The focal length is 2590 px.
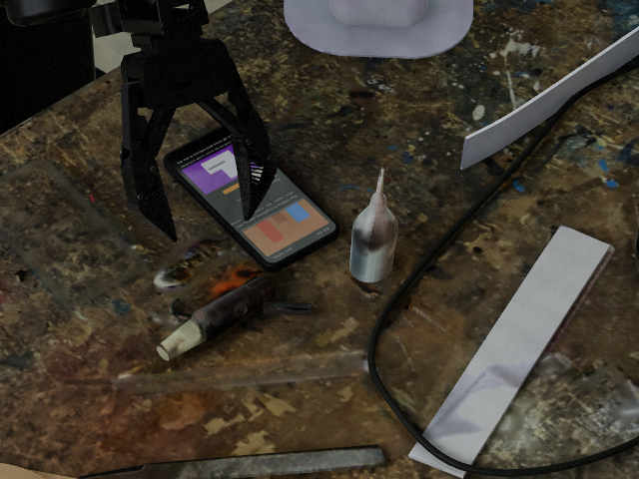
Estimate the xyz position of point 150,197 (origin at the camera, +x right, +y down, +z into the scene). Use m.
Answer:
(-0.142, -0.036, 2.172)

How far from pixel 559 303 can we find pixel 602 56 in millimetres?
282

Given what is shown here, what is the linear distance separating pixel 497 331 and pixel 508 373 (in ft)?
0.153

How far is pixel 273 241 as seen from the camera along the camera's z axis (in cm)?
227.6

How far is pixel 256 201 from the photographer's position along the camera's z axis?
2.222 m

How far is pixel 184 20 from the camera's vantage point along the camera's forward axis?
83.83 inches

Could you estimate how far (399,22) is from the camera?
8.110 ft

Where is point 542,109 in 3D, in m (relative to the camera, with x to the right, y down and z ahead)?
(0.205, -0.119, 2.378)

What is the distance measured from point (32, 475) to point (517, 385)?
41.2cm

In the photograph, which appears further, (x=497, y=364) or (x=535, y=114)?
(x=535, y=114)

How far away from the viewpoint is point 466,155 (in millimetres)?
2339

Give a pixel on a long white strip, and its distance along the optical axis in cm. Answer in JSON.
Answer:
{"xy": [570, 84], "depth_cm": 238.7}

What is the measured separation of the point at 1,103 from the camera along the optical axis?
287.7 centimetres

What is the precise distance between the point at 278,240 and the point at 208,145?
0.441 feet

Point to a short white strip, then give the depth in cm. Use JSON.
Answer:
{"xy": [477, 385], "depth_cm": 217.5}

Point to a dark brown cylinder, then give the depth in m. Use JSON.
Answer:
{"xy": [213, 318], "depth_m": 2.193}

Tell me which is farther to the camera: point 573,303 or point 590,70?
point 590,70

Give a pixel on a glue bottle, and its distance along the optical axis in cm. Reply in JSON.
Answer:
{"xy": [368, 230], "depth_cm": 221.6}

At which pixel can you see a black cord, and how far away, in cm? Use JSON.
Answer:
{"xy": [383, 390], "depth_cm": 216.3}

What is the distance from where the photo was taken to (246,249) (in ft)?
7.470

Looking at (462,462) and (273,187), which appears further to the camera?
(273,187)

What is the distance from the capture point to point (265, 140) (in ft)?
7.235

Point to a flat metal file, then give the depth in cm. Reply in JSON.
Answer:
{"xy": [313, 459], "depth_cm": 211.9}
